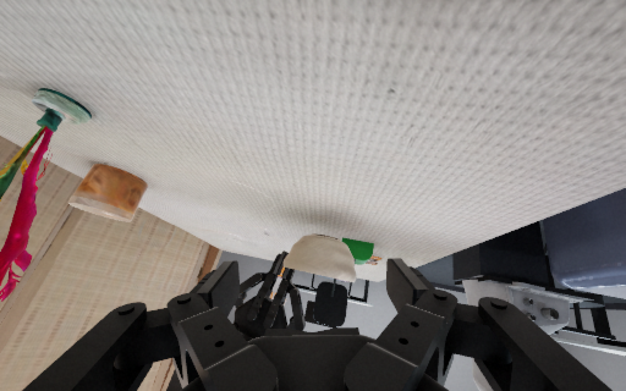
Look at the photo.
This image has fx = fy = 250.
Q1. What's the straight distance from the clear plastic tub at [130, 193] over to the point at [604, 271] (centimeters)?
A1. Approx. 73.6 cm.

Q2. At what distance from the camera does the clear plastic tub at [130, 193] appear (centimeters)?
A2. Approx. 39.4 cm.

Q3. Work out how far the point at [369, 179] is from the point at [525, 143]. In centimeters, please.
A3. Approx. 12.4 cm.

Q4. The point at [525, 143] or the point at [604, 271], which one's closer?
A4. The point at [525, 143].

